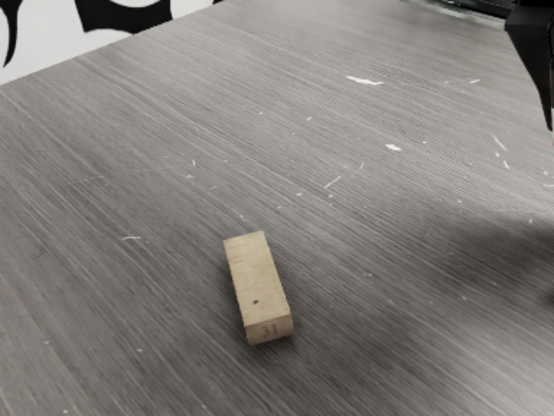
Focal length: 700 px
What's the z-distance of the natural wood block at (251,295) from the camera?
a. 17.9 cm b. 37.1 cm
b

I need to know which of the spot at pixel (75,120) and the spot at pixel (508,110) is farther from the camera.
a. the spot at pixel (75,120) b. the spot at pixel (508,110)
a

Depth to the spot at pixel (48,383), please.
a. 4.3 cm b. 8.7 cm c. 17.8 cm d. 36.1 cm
d

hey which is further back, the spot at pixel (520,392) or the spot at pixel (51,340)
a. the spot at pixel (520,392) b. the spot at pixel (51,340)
b

